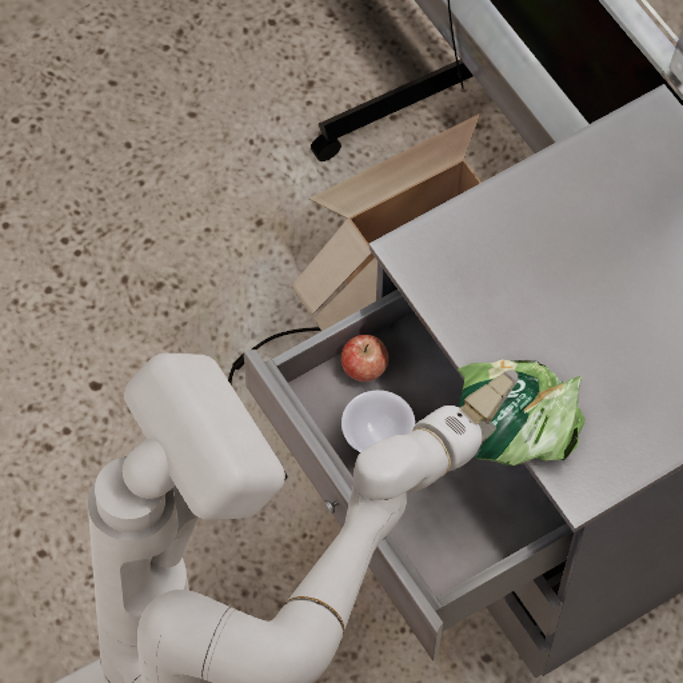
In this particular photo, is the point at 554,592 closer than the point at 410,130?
Yes

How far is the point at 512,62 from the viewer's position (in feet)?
13.685

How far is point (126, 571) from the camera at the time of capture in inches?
116.26

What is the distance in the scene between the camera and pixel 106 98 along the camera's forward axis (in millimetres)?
4614

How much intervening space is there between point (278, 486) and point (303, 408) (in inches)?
29.45

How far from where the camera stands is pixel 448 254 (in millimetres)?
3529

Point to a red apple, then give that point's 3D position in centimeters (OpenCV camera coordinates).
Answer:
[364, 354], at (4.0, 2.1, 362.3)

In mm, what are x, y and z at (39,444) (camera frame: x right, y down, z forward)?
(-598, 205, 4229)

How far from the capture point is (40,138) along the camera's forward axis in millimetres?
4565

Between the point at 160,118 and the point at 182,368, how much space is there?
1.858m

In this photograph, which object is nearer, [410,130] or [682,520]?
[682,520]

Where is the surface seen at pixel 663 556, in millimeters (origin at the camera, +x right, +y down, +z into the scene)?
(565, 378, 3751)

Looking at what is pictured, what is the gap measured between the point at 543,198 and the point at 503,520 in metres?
0.544

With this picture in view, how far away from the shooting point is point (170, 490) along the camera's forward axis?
9.471 ft

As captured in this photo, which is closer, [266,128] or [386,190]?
[386,190]

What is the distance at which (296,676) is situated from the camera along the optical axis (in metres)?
2.805

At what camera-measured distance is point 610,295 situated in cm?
349.5

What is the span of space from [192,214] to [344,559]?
1660mm
